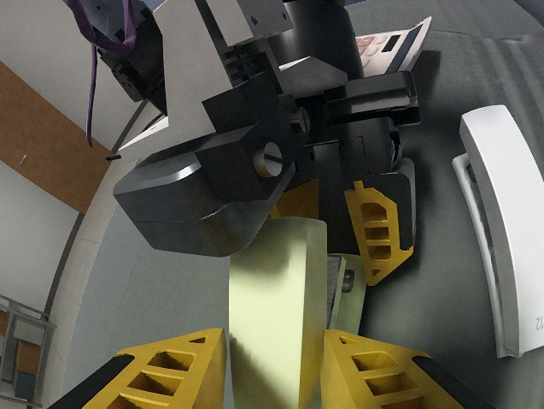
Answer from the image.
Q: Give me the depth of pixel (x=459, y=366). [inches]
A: About 3.7 inches.
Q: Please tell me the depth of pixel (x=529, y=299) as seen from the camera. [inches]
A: Roughly 2.6 inches.
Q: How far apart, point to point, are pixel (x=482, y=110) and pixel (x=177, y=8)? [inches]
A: About 5.3 inches, straight-line.
